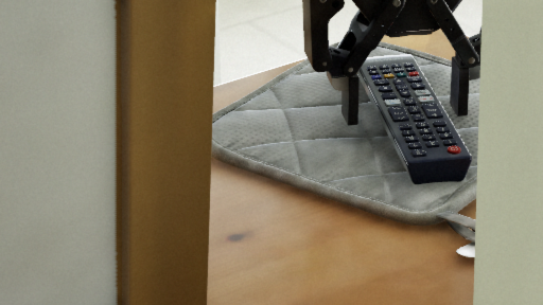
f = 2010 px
The nearer to the camera, of pixel column 100, row 249 and the remote control @ column 401, row 87, is pixel column 100, row 249.
Given pixel column 471, row 225 and pixel column 80, row 89, the farther one from the lens is pixel column 471, row 225.
Measured from the camera, pixel column 241, row 177 is 1.4 m away.
Of pixel column 451, row 230 and pixel column 86, row 174, the lower depth value goes to pixel column 86, row 174.
The straight-line distance between pixel column 471, row 225 and pixel column 100, row 249 is 0.4 m.
Measured in 3D, the distance from pixel column 241, row 177 to pixel column 86, row 174 is 0.4 m.
Seen from the camera, pixel column 362, row 11 lies at a depth of 1.3 m.
